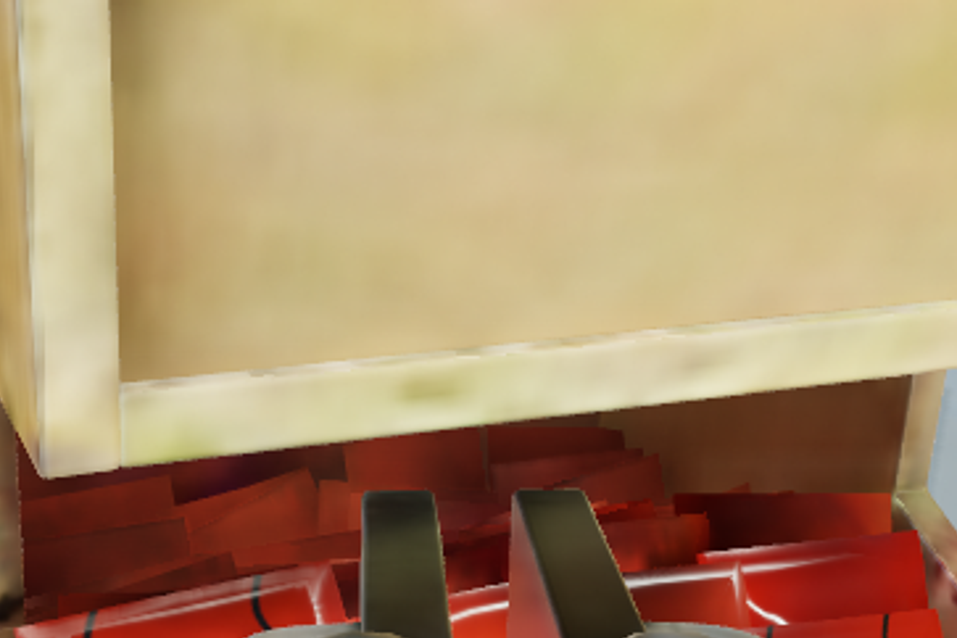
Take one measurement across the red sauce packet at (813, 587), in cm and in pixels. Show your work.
Physical size ≈ 1.3 cm
Edges: (808, 541), (817, 621)
Apparent size = √((817 - 808)² + (621 - 541)²) = 81 px
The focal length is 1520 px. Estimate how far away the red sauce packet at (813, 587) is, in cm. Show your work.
Distance = focal length · physical size / apparent size = 1520 · 1.3 / 81 = 24.4 cm
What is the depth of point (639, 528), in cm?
24.3
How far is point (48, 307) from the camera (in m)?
0.13
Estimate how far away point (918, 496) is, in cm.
26.4
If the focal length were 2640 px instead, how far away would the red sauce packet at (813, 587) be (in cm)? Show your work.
Distance = focal length · physical size / apparent size = 2640 · 1.3 / 81 = 42.4 cm
